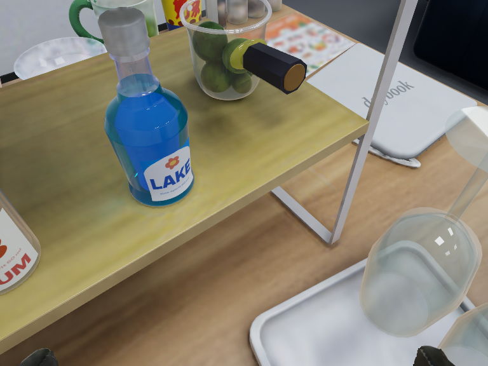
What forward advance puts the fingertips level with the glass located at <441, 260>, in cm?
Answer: 13.2 cm
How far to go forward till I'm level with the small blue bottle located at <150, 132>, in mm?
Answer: 104 mm
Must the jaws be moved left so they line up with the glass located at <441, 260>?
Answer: No
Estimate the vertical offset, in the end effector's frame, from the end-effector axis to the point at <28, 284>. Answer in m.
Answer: Down by 0.047 m
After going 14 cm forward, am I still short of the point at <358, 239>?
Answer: Yes
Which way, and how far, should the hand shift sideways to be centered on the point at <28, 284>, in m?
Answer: Left by 0.105 m
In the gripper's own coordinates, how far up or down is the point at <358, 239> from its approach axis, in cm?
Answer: Down by 16.1 cm
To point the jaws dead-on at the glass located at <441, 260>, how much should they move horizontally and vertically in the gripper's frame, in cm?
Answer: Right by 13.4 cm, down by 7.9 cm
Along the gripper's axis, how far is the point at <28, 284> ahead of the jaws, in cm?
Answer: 7.6 cm
